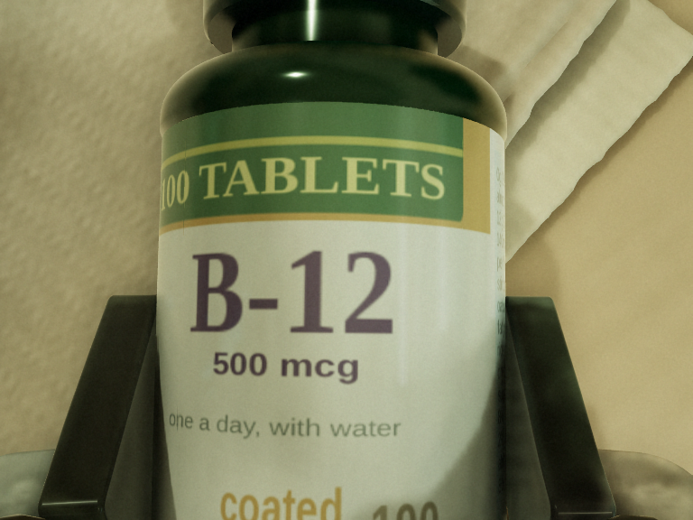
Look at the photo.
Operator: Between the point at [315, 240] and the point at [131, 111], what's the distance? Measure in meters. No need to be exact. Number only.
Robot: 0.06
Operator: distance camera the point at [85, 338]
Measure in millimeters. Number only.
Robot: 140
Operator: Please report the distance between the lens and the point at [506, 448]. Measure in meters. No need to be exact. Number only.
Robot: 0.11
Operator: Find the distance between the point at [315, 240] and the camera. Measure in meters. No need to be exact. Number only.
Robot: 0.10
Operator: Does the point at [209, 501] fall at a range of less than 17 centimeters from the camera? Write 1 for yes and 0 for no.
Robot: 1
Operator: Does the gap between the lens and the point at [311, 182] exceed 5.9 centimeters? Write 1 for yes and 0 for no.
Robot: 1
